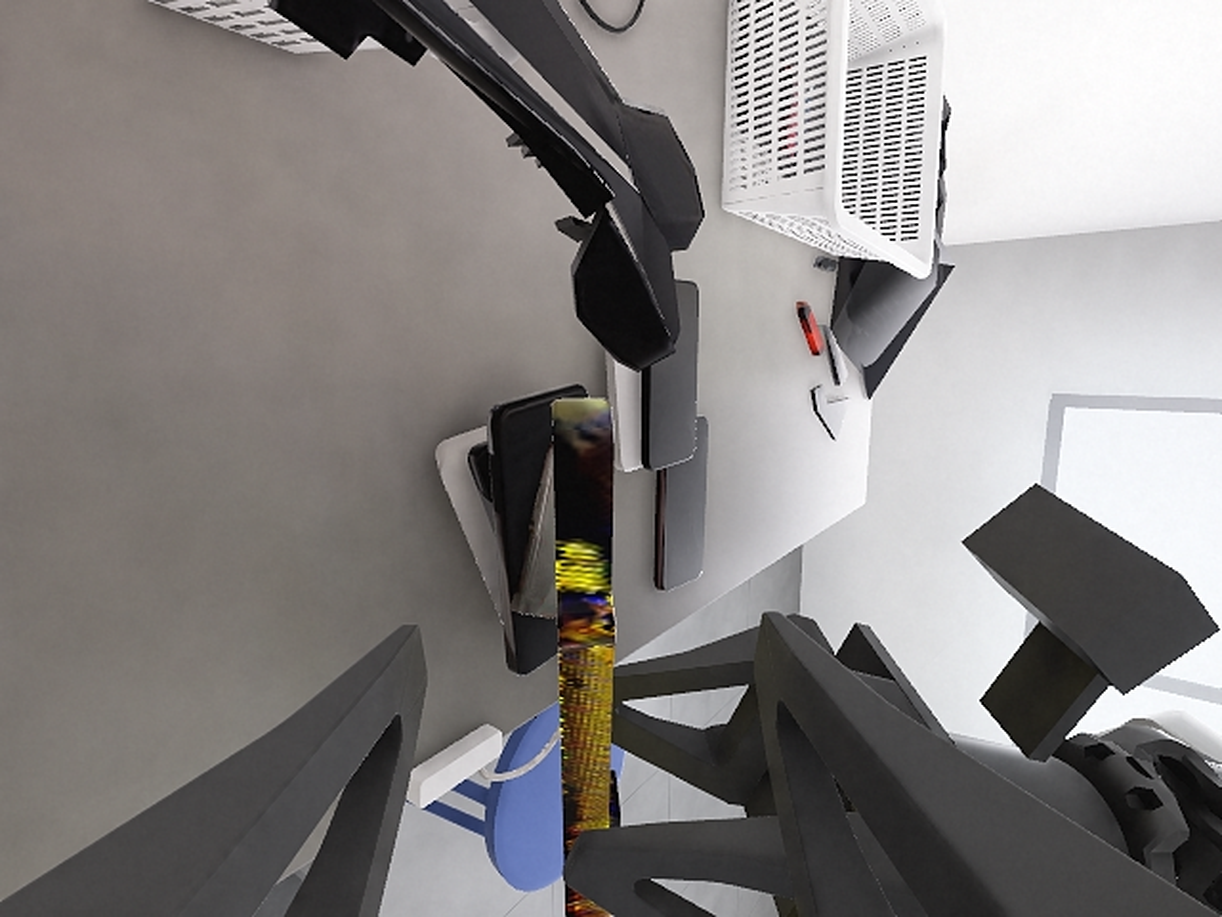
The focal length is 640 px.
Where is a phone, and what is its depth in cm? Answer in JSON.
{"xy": [682, 535], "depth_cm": 57.8}
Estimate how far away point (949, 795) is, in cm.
6.2
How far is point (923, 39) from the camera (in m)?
0.774
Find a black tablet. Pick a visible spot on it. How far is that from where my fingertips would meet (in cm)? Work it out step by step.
Where the fingertips would meet: pixel (590, 644), depth ≈ 11.5 cm
Black tablet: pixel (531, 644), depth ≈ 38.1 cm
Ahead = object depth - fingertip depth = 38.1 - 11.5 = 26.6 cm
Right of the fingertips ≈ -4.3 cm
Down from the fingertips ≈ 7.8 cm
Straight-line distance = √(ahead² + right² + down²) = √(26.6² + (-4.3)² + 7.8²) = 28.1 cm
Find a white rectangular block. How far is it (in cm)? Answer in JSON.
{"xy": [468, 761], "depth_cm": 38.5}
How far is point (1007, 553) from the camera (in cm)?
16.2
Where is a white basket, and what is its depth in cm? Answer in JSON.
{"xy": [810, 197], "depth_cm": 53.3}
